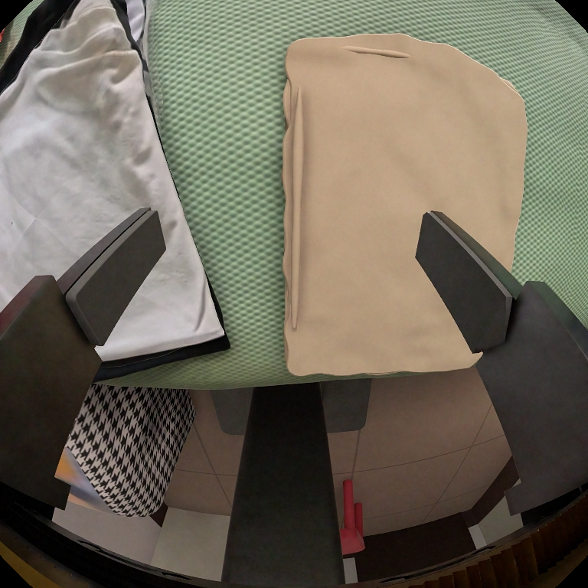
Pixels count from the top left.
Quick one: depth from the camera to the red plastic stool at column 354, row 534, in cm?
74.7 cm.
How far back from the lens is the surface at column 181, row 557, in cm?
83.8 cm.
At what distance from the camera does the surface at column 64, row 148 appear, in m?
0.117 m.
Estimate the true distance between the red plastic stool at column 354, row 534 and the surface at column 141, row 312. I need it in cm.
113.4 cm.
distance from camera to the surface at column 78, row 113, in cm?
10.6 cm.
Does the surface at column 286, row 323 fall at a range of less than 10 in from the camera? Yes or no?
Yes.
